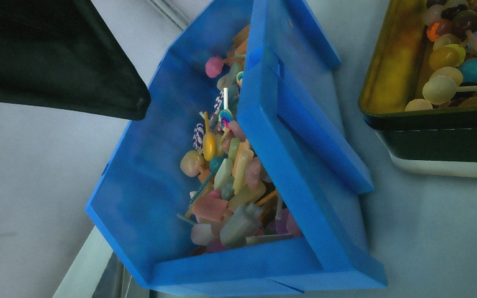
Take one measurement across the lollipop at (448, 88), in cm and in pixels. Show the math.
Physical size ≈ 1.1 cm
Edges: (444, 76), (452, 97)
Size in the image = sqrt((452 - 444)^2 + (97 - 76)^2) = 22 px
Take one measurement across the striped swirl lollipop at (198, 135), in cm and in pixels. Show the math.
Physical size ≈ 2.5 cm
Edges: (196, 150), (200, 123)
Size in the image = sqrt((200 - 196)^2 + (150 - 123)^2) = 27 px
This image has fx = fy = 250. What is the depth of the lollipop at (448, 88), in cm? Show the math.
Distance from the camera = focal length * physical size / size in the image = 250 * 1.1 / 22 = 12.5 cm
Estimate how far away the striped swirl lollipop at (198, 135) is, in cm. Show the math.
Distance from the camera = focal length * physical size / size in the image = 250 * 2.5 / 27 = 23.1 cm
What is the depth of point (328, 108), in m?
0.183
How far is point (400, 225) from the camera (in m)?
0.136
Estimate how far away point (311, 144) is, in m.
0.128
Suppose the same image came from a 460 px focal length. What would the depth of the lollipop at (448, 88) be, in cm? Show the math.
Distance from the camera = focal length * physical size / size in the image = 460 * 1.1 / 22 = 23.0 cm
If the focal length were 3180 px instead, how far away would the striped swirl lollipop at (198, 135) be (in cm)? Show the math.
Distance from the camera = focal length * physical size / size in the image = 3180 * 2.5 / 27 = 294.4 cm
